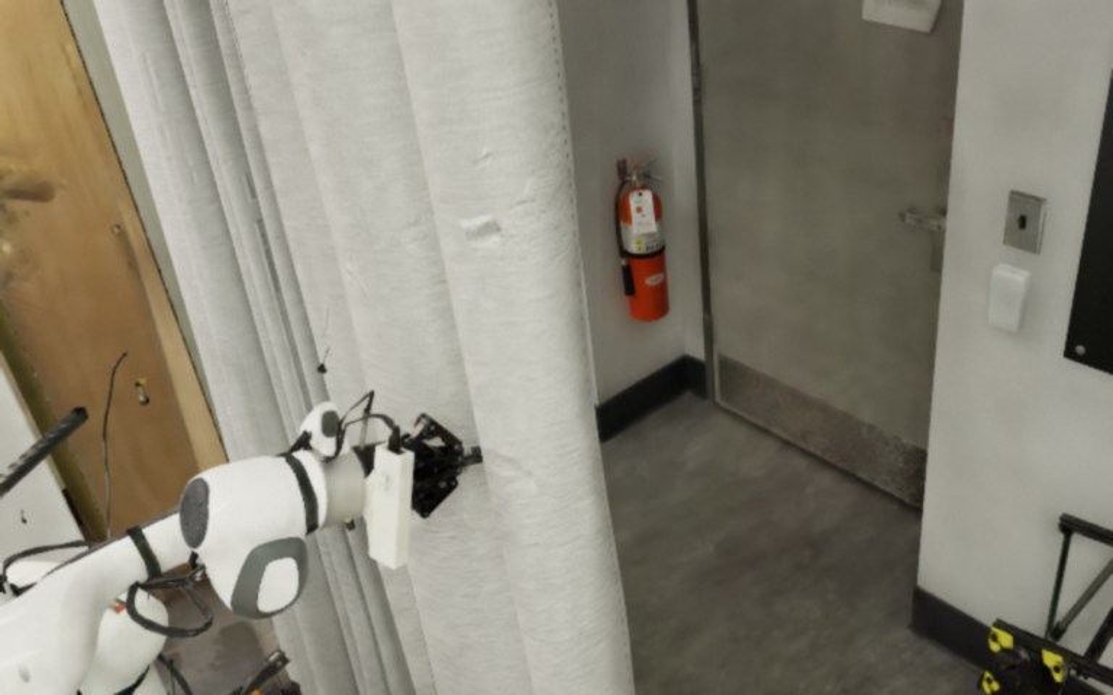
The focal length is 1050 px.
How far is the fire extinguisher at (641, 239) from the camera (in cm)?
315.0
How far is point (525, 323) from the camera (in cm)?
111.6
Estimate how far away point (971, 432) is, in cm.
225.0
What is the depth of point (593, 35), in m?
2.856
